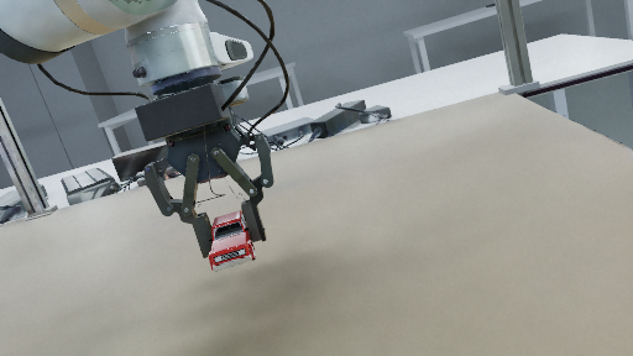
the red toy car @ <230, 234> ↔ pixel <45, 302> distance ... 357 mm.
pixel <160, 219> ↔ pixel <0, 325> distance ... 338 mm.
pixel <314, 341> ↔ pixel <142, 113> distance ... 273 mm.
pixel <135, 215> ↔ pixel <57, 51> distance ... 618 mm.
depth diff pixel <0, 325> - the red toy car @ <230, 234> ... 134 mm.
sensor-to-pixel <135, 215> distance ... 1090 mm.
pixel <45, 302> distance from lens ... 759 mm.
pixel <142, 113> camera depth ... 523 mm.
